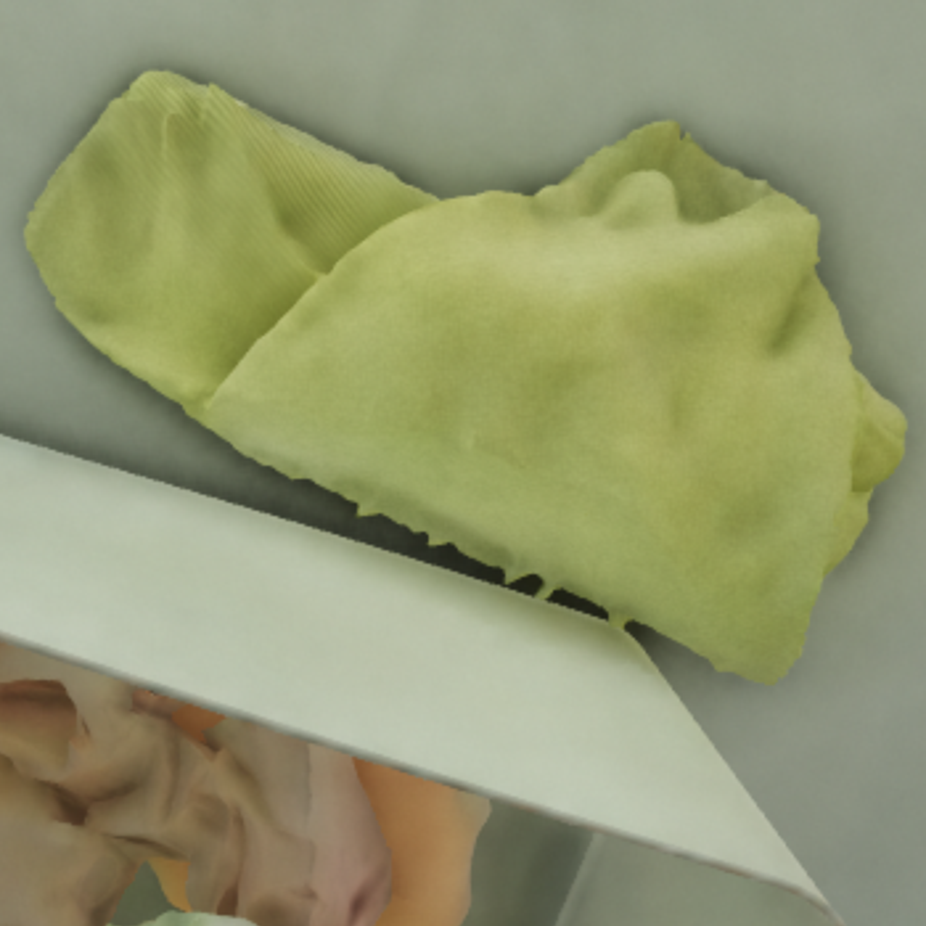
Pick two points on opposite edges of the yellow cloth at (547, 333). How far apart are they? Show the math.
Real span: about 24.0 cm
Opposite edges: (92, 129), (880, 483)
Span in the image = sqrt((880 - 92)^2 + (483 - 129)^2) = 864 px
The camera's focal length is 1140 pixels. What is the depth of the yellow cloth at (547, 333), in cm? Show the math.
Depth = focal length * real span / span in the image = 1140 * 24.0 / 864 = 31.7 cm
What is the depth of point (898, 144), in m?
0.322
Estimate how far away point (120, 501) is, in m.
0.315
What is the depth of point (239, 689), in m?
0.216
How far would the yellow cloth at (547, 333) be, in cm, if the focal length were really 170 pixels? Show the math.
Depth = focal length * real span / span in the image = 170 * 24.0 / 864 = 4.7 cm
